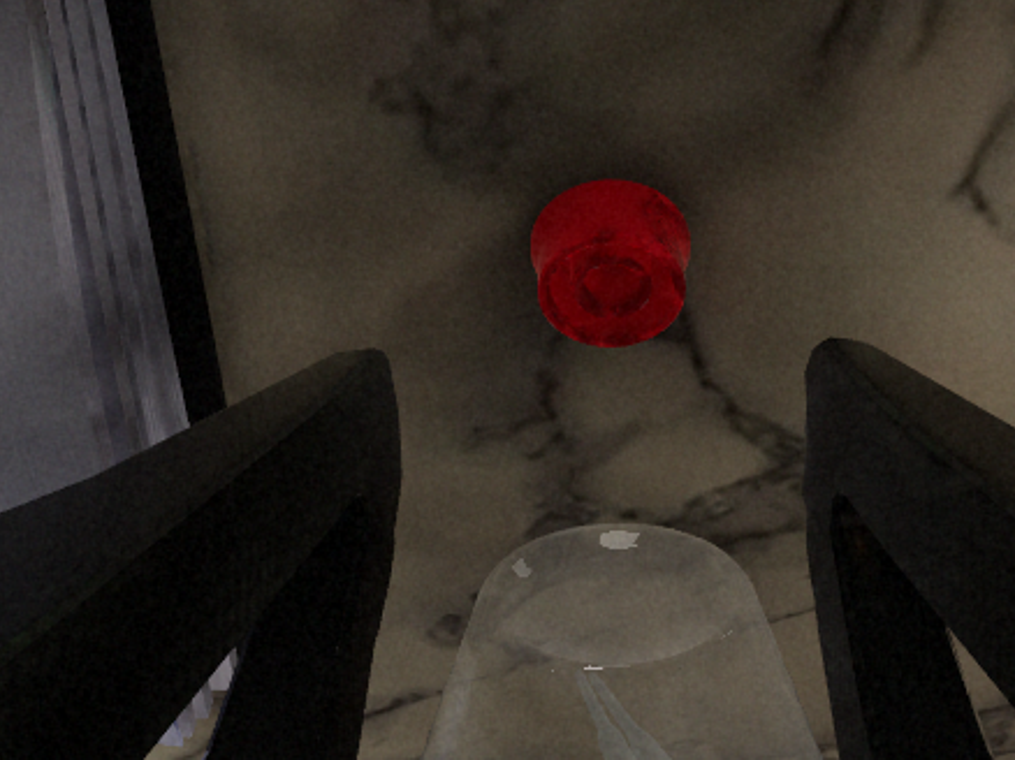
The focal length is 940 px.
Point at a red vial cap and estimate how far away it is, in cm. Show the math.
Position in the image: (636, 237)
Edge pixels: (610, 178), (610, 346)
Span in the image = 346 - 178 = 168 px
Real span ~ 1.9 cm
Depth = focal length * real span / span in the image = 940 * 1.9 / 168 = 10.6 cm
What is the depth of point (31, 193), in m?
0.08
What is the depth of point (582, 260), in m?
0.10
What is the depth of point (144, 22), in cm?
8.7
